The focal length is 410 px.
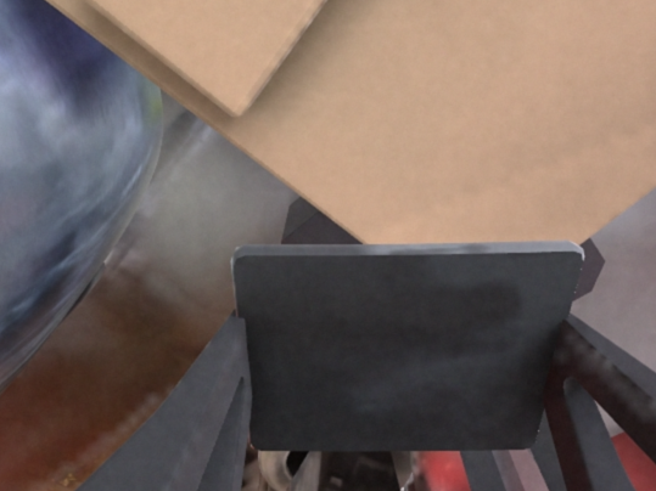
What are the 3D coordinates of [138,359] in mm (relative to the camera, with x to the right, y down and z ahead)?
(-679, 408, 1471)

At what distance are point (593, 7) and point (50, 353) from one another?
176.0 cm

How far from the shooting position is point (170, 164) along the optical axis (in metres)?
1.12

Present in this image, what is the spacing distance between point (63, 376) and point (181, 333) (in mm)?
518

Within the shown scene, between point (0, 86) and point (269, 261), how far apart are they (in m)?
0.38

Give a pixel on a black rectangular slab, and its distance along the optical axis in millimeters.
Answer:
(447, 317), 88 millimeters

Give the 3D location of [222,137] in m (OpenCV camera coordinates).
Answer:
(-0.277, -0.282, 1.079)

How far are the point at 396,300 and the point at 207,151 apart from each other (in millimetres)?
1097

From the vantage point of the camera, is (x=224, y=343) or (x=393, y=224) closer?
(x=224, y=343)

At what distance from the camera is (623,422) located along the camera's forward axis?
71 mm

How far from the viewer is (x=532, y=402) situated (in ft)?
0.32

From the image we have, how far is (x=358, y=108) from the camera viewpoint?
0.622 ft

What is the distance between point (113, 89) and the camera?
48.6 centimetres

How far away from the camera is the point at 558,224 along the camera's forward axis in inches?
8.57

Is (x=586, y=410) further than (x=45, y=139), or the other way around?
(x=45, y=139)

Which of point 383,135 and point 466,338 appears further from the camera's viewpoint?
point 383,135

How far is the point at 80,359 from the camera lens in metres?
1.47

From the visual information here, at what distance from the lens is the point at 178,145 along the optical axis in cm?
109.0
